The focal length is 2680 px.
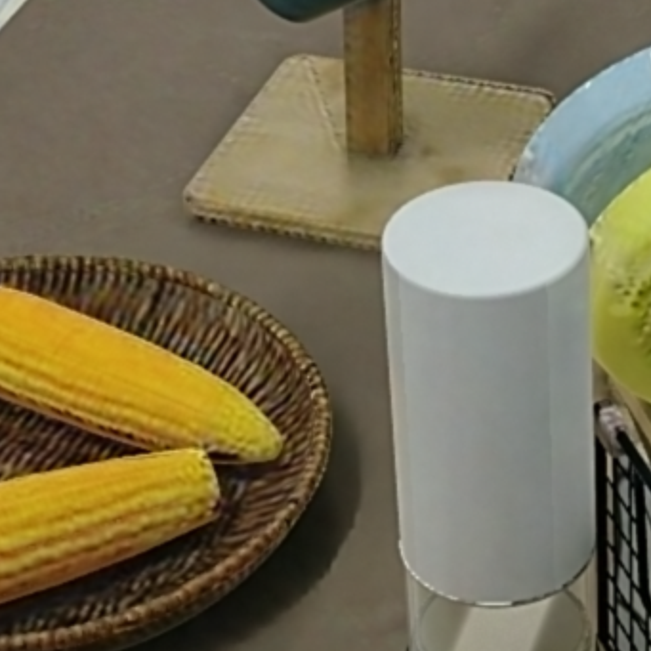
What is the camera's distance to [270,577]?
1.180m

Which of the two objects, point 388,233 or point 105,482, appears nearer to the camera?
point 388,233

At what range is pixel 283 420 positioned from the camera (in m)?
1.242

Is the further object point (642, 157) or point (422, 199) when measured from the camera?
point (642, 157)

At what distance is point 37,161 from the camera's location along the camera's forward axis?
4.827 feet

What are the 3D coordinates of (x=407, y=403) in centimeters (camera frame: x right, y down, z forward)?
(2.4, 2.3, 80.1)

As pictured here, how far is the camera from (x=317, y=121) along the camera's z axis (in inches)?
57.58

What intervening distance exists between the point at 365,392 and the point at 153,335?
10.9 cm

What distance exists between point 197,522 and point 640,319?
0.778 feet

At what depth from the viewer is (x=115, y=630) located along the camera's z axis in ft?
3.623

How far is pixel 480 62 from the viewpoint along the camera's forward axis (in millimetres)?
1530

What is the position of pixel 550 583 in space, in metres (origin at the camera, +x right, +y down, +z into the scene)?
(0.070, 0.080, 0.830)

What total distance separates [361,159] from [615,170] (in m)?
0.316

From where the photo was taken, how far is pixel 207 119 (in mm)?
1497

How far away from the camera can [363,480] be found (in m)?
1.230

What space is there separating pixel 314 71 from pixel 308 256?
0.166 meters

